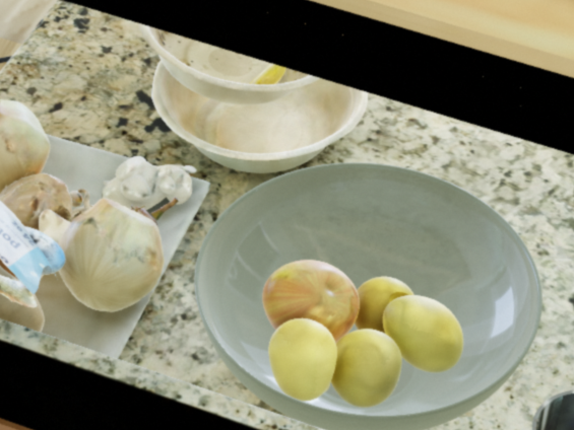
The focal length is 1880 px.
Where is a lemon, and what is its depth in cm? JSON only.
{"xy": [373, 384], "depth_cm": 158.0}
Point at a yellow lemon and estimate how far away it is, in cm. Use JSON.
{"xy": [428, 339], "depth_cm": 159.1}
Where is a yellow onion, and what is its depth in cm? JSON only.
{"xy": [116, 255], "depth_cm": 160.8}
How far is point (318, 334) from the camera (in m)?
1.57
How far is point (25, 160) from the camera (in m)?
1.71
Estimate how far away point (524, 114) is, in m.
1.16
